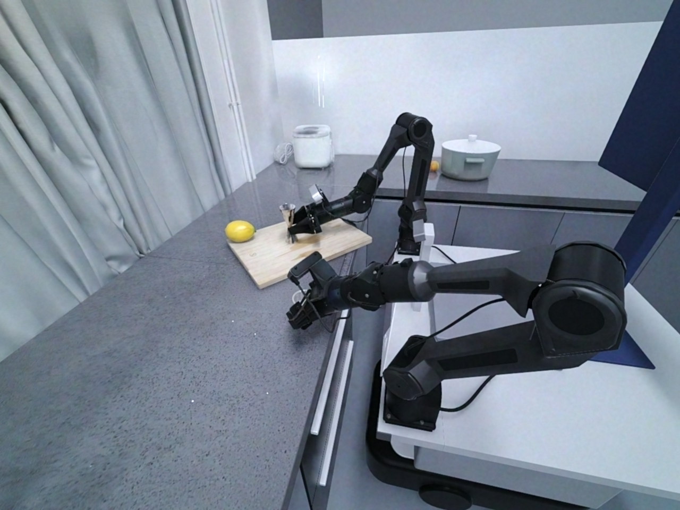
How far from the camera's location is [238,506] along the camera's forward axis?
365 mm

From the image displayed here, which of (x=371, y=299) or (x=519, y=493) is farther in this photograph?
(x=519, y=493)

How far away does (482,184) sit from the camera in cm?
129.8

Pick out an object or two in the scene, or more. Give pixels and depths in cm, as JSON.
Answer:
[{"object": "silver metal jigger", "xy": [287, 213], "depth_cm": 80.8}, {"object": "rice cooker", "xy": [311, 152], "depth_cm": 148.6}, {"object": "yellow lemon", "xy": [237, 232], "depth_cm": 84.7}, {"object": "pot lid", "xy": [477, 147], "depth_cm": 125.8}]

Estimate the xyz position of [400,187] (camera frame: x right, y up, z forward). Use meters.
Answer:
(0.275, 0.309, 1.292)

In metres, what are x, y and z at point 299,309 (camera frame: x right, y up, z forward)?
(-0.075, -0.102, 0.524)

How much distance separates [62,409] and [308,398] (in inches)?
16.27

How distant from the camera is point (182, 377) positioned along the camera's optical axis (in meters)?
0.52

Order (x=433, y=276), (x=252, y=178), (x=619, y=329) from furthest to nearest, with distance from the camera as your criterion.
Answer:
(x=252, y=178) → (x=433, y=276) → (x=619, y=329)

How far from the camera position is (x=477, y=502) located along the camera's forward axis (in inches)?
35.83

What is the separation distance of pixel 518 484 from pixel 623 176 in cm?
85.4

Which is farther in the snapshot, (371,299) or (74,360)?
(74,360)

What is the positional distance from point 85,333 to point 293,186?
3.084 ft

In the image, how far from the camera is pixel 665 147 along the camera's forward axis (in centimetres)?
53.8

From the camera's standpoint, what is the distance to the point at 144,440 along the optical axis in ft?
1.42

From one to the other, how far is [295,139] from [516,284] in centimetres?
140.3

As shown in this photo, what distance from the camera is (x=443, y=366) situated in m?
0.41

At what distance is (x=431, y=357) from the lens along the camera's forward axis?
41.5 cm
